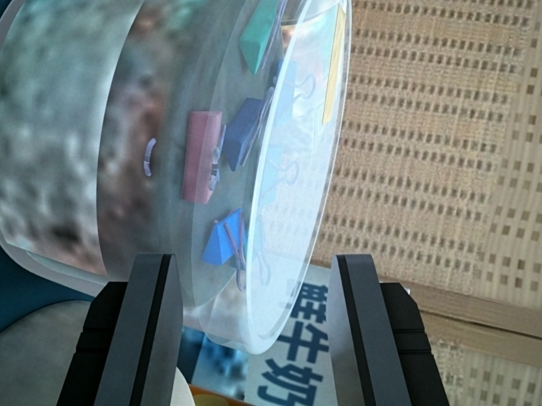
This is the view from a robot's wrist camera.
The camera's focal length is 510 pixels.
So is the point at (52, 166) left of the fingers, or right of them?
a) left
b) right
a)
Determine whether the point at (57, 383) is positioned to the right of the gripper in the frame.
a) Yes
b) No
b)
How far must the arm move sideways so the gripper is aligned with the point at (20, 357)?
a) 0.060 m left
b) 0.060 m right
a)
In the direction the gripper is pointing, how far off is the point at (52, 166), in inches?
0.9 in.
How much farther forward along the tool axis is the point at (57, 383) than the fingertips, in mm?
6 mm.
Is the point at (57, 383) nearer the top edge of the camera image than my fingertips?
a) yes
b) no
b)
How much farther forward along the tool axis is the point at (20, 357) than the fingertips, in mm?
11 mm.
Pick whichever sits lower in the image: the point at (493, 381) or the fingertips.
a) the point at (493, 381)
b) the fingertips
a)
